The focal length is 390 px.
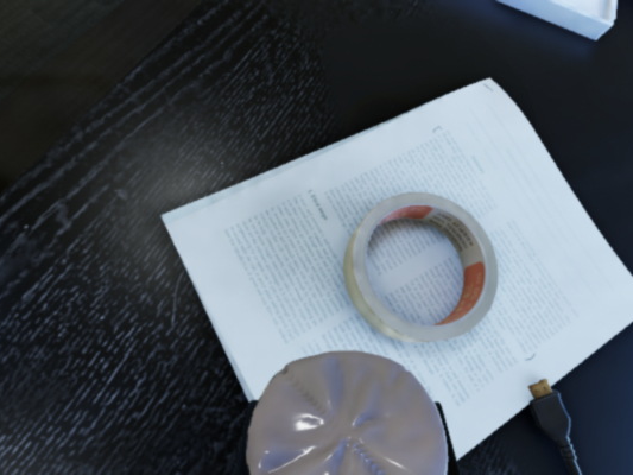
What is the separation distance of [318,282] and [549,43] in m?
0.308

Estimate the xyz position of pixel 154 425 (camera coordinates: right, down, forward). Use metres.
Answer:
(-0.092, 0.107, 0.229)

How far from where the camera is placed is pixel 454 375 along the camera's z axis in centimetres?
25.3

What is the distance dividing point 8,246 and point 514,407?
1.083 ft

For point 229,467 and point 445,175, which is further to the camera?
point 445,175

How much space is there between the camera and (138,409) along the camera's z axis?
0.757 feet

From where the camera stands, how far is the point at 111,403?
0.753ft

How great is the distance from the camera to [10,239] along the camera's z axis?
246 millimetres

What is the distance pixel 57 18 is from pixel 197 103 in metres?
1.133

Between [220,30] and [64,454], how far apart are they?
29.6 cm

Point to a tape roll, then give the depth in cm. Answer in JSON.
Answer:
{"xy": [473, 296], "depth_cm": 24.9}

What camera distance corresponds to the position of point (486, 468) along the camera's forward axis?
24.6 cm

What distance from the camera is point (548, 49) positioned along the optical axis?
13.70 inches

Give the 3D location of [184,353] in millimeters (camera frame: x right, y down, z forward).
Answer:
(-79, 70, 242)

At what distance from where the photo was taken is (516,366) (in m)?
0.259

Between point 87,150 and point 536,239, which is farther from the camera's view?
point 536,239

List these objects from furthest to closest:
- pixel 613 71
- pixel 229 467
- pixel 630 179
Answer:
pixel 613 71 → pixel 630 179 → pixel 229 467

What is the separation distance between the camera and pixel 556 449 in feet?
0.836

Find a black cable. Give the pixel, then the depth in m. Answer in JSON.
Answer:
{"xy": [550, 404], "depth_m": 0.249}
